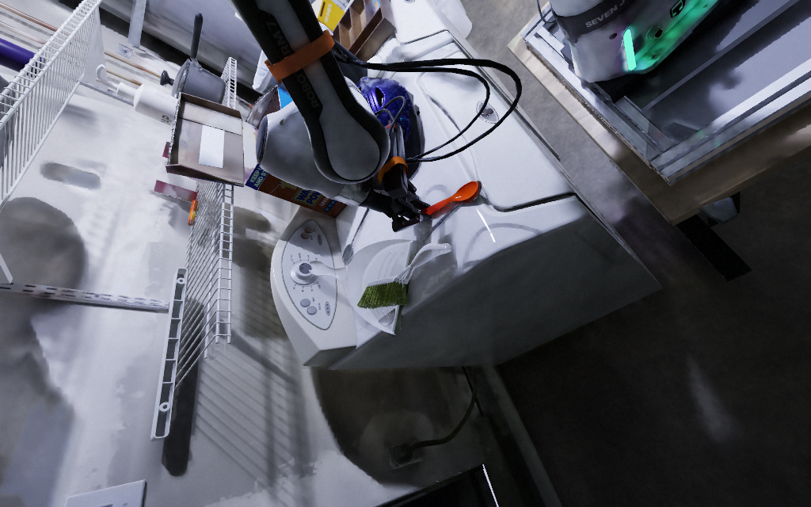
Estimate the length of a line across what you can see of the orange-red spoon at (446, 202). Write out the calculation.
True size ≈ 12.4 cm
Opposite edges: (428, 214), (478, 184)
Apparent size = √((478 − 428)² + (214 − 184)²) = 58 px
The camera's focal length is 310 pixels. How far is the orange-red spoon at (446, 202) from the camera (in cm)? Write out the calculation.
Distance = focal length × true size / apparent size = 310 × 12.4 / 58 = 66.3 cm
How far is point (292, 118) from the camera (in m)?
0.43
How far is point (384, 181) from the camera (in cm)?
49.8
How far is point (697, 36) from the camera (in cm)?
47.4
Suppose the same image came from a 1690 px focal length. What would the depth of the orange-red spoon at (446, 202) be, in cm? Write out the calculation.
Distance = focal length × true size / apparent size = 1690 × 12.4 / 58 = 361.3 cm
